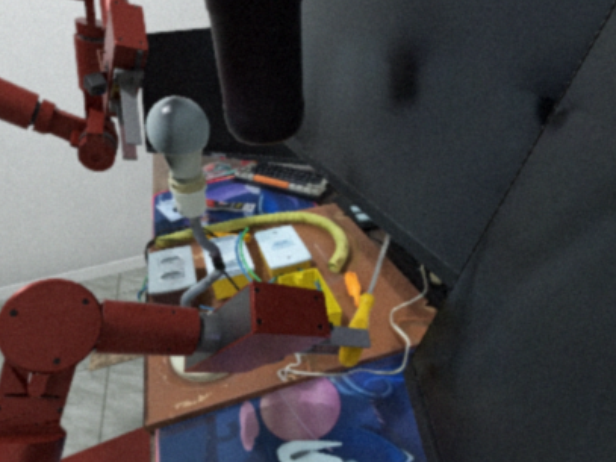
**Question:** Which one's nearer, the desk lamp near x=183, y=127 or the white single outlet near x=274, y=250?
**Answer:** the desk lamp

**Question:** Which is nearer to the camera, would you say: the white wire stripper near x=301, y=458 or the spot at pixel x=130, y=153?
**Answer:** the white wire stripper near x=301, y=458

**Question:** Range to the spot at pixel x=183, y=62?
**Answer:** about 999 millimetres

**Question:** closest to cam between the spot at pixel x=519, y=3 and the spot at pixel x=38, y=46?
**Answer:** the spot at pixel x=519, y=3

